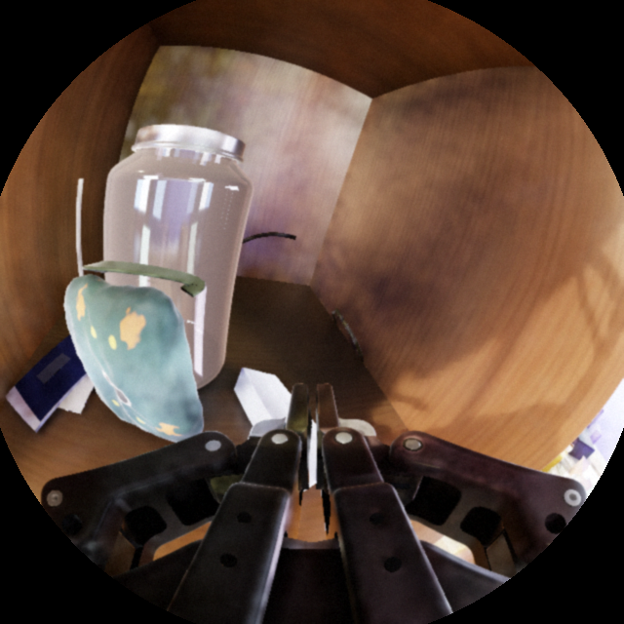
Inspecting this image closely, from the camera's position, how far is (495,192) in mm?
113

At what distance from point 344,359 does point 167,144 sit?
0.237m

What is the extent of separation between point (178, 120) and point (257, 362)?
327 mm

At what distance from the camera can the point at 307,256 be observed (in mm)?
370

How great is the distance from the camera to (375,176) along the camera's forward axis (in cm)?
24.5

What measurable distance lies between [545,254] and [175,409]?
216mm

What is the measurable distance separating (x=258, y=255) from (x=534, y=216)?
0.341 metres

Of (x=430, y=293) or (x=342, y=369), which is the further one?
(x=342, y=369)

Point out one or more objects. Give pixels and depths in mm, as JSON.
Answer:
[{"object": "teal pouch", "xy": [123, 365], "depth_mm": 67}, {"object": "thin white rod", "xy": [77, 209], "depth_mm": 107}]

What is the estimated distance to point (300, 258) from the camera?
368mm

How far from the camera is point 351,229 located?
0.291 metres

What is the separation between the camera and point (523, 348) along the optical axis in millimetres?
97

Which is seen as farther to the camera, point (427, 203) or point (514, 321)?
point (427, 203)

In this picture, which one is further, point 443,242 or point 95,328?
point 443,242

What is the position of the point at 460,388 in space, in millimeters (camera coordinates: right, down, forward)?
(109, 56, 137)

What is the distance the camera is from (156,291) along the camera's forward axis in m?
0.070

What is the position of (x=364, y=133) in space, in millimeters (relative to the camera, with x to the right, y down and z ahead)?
(79, -272, 268)

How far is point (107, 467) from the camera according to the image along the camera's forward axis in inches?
1.20
